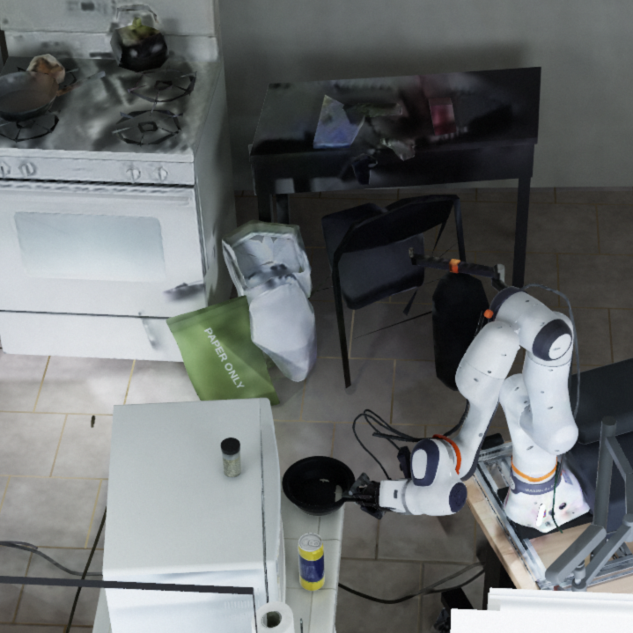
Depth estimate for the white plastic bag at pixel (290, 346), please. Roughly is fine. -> Looks like 5.7 m.
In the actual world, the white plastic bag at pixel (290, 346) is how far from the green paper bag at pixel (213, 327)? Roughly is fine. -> roughly 0.3 m
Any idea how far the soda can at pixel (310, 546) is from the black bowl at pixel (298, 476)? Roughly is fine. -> 0.4 m or so.
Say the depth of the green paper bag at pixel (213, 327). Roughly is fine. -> It's 5.6 m away.
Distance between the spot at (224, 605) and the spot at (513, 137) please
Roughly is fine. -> It's about 2.5 m.
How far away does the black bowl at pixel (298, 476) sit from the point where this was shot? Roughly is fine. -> Depth: 4.3 m.
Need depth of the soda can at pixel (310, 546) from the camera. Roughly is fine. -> Around 4.0 m.
